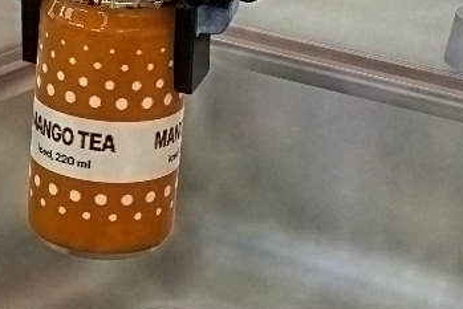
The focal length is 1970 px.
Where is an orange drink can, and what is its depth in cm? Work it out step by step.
Pixel: (130, 153)
Opposite edges: (33, 107), (182, 117)
Apparent span = √((182 − 33)² + (117 − 107)²) = 149 px
True span ≈ 5.7 cm
Depth = focal length × true span ÷ apparent span = 1970 × 5.7 ÷ 149 = 75.4 cm
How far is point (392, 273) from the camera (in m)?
0.88
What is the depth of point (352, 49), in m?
0.91
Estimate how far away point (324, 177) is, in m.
0.89
